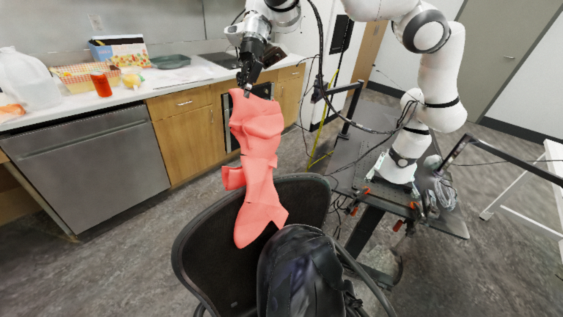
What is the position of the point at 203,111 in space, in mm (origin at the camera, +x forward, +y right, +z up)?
(1630, -590, 357)

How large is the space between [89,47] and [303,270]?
6.138 ft

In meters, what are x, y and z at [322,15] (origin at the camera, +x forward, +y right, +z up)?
(2.102, 0.404, 1.389)

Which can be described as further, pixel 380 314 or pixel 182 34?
pixel 182 34

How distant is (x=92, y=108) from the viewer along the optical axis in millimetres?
1105

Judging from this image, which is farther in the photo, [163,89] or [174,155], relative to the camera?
[174,155]

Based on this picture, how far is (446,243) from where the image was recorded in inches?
66.71

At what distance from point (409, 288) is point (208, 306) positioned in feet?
4.462

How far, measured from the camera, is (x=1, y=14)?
1153 mm

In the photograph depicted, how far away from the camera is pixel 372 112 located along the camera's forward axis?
5.634 feet

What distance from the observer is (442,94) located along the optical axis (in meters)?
0.718

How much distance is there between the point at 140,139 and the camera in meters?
1.352

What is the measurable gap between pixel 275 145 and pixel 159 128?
1.096 m

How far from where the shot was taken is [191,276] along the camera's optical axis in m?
0.567

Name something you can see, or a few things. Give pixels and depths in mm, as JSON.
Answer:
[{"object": "cupboard door", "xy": [181, 159], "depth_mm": 1680}, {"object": "water jug", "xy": [19, 75], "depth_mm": 909}, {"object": "drawer", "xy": [157, 112], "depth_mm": 1368}, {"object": "dishwasher door", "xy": [85, 152], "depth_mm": 1164}, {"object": "black backpack", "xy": [295, 279], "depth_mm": 622}, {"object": "pink cloth", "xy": [253, 129], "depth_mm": 635}]

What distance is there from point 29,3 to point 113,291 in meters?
1.680

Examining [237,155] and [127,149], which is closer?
[127,149]

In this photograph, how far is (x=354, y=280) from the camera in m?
1.401
